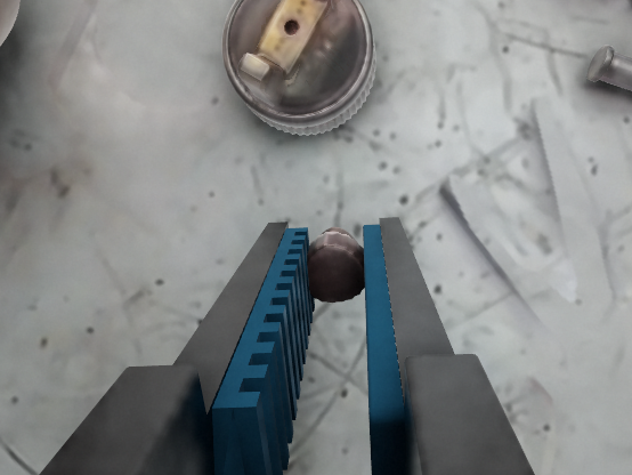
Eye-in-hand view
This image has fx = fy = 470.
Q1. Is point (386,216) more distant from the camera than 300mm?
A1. no

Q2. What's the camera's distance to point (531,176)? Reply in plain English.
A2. 123mm from the camera.

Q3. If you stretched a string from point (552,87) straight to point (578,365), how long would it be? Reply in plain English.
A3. Roughly 77mm in a straight line.

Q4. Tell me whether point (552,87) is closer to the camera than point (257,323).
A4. no

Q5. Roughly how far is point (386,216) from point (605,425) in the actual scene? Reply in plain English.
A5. The distance is about 85mm.

